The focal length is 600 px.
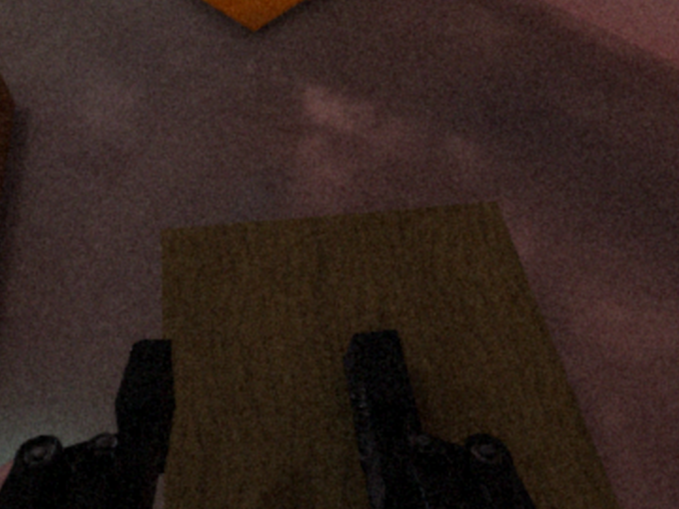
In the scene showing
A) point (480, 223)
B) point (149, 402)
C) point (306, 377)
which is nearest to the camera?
point (149, 402)

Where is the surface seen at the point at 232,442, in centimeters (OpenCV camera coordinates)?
(-3.5, 5.8, 19.6)

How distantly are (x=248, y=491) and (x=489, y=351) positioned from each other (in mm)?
94

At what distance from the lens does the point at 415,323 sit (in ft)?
0.733

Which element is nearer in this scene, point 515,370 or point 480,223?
point 515,370

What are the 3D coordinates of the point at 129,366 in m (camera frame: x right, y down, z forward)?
(-0.041, 0.022, 0.117)

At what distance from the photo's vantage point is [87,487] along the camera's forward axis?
0.309 ft

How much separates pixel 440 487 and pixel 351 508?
10.0 centimetres

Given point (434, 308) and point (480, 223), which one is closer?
point (434, 308)

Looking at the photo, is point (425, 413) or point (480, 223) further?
point (480, 223)

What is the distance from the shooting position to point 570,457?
0.688ft

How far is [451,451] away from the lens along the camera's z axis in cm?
11.2

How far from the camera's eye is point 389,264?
23.3 centimetres

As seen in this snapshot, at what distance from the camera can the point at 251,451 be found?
195 mm

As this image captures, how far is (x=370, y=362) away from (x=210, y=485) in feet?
0.304

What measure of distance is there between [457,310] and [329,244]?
52 mm

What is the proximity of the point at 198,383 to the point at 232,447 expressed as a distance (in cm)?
2.3

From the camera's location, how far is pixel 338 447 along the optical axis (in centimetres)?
20.0

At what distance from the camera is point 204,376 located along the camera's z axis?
20.4 centimetres

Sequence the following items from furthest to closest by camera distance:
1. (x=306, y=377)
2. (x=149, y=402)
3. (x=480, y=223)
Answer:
(x=480, y=223) > (x=306, y=377) > (x=149, y=402)

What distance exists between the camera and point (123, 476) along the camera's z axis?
0.100m

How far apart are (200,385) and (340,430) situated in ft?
0.156

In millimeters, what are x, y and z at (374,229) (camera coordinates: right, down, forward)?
(13, -11, 240)
